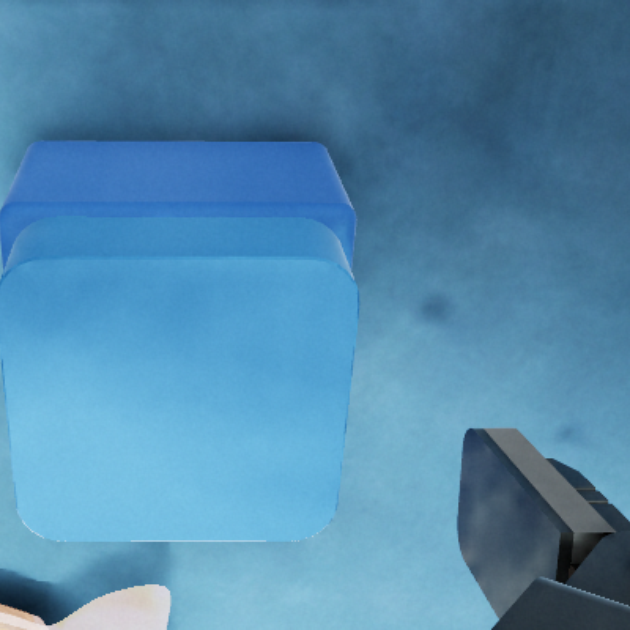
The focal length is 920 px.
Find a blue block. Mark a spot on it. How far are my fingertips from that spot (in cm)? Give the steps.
Where the fingertips would meet: at (192, 471), depth: about 15.2 cm
Blue block: at (213, 426), depth: about 16.6 cm
Forward = object depth - fingertip depth = 16.6 - 15.2 = 1.4 cm
Right of the fingertips: about 0.4 cm
Down from the fingertips: about -0.6 cm
Straight-line distance = sqrt(forward^2 + right^2 + down^2) = sqrt(1.4^2 + 0.4^2 + (-0.6)^2) = 1.6 cm
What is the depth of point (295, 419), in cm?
16.5
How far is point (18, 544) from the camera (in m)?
0.250
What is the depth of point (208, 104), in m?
0.193
